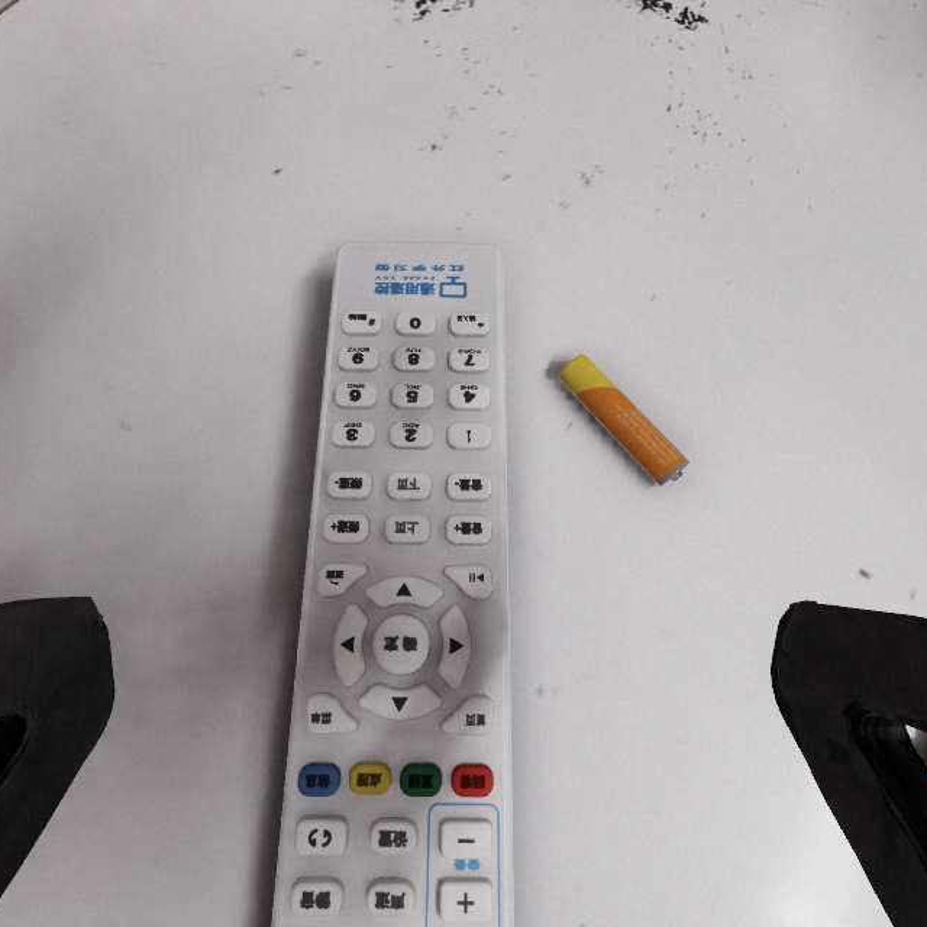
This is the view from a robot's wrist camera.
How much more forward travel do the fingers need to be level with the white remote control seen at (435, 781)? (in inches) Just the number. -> 1.1
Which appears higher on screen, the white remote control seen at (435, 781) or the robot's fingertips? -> the robot's fingertips
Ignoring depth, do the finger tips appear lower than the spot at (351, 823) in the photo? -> no
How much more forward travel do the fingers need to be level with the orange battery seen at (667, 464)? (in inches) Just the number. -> 3.0
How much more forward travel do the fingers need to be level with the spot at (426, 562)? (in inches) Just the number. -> 2.1
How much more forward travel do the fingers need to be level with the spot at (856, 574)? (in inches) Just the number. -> 2.7
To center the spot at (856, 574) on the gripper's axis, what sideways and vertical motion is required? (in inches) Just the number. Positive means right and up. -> (4.3, -0.8)
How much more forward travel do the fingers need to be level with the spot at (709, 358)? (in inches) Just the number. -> 4.1
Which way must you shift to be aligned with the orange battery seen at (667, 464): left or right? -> right
